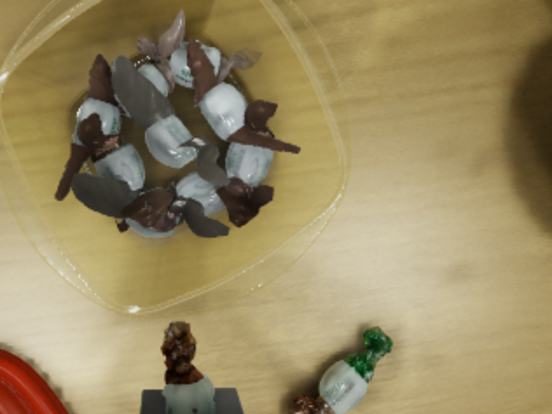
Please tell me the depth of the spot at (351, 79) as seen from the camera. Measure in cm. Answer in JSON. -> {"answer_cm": 32.0}
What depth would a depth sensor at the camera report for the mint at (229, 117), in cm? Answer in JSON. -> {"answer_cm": 29.4}
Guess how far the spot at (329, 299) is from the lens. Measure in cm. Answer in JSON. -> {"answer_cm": 32.3}
